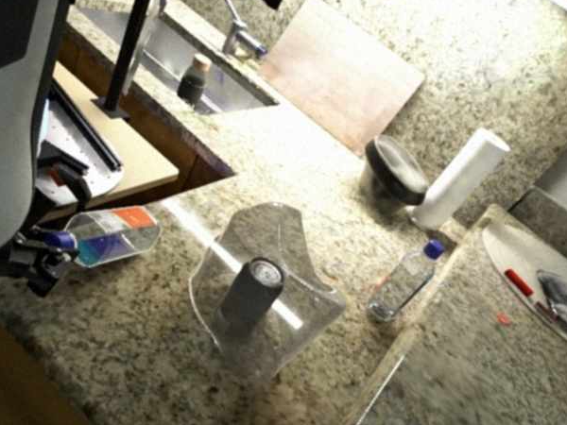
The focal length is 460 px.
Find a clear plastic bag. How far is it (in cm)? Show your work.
Location: (234, 288)
Edge pixels: (228, 223), (295, 355)
Size in the image = sqrt((295 - 228)**2 + (355 - 223)**2) = 148 px
True size ~ 19.7 cm
Depth = focal length * true size / size in the image = 460 * 19.7 / 148 = 61.2 cm
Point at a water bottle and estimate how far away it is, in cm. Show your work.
Location: (105, 245)
Edge pixels: (106, 209), (119, 258)
Size in the image = sqrt((119 - 106)**2 + (258 - 209)**2) = 51 px
True size ~ 6.9 cm
Depth = focal length * true size / size in the image = 460 * 6.9 / 51 = 62.2 cm
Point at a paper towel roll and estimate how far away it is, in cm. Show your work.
Location: (439, 204)
Edge pixels: (417, 228), (496, 137)
Size in the image = sqrt((496 - 417)**2 + (228 - 137)**2) = 121 px
True size ~ 30.1 cm
Depth = focal length * true size / size in the image = 460 * 30.1 / 121 = 114.4 cm
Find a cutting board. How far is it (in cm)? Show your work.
Location: (317, 66)
Edge pixels: (284, 30), (393, 117)
Size in the image = sqrt((393 - 284)**2 + (117 - 30)**2) = 139 px
True size ~ 45.7 cm
Depth = focal length * true size / size in the image = 460 * 45.7 / 139 = 151.2 cm
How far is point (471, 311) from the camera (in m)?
0.838
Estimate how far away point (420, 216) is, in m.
1.269
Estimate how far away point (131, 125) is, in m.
1.190
